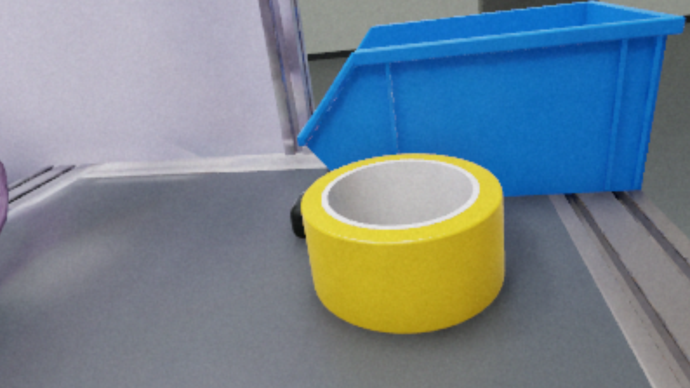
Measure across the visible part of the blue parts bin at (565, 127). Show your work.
Physical size ≈ 21.0 cm
Edges: (316, 108), (656, 93)
Size in the image = sqrt((656 - 316)^2 + (108 - 93)^2) = 340 px
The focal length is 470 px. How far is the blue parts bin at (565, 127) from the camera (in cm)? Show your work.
Distance from the camera = focal length * physical size / size in the image = 470 * 21.0 / 340 = 29.0 cm
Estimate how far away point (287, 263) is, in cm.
27.9
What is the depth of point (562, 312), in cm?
21.3
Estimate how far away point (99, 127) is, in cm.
51.5
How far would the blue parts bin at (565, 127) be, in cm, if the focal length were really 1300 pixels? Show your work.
Distance from the camera = focal length * physical size / size in the image = 1300 * 21.0 / 340 = 80.3 cm
